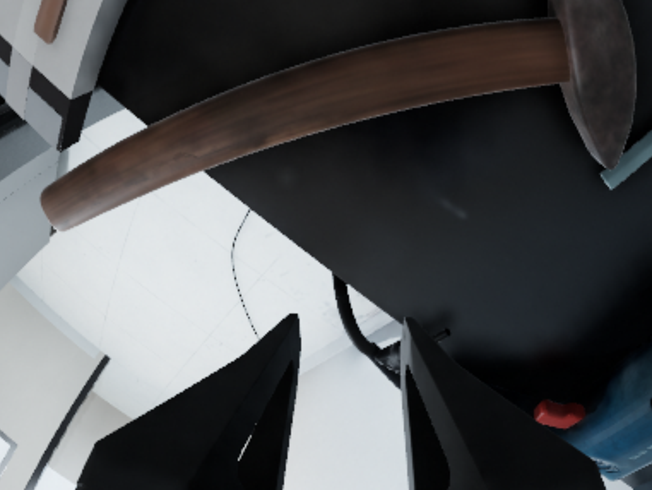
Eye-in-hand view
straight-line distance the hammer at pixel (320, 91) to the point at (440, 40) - 4.2cm
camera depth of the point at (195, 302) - 164.0cm
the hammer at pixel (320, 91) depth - 11.1cm
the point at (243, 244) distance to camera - 135.0cm
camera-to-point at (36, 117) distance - 14.7cm
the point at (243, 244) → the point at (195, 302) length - 50.6cm
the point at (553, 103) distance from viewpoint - 10.8cm
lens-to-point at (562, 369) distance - 18.4cm
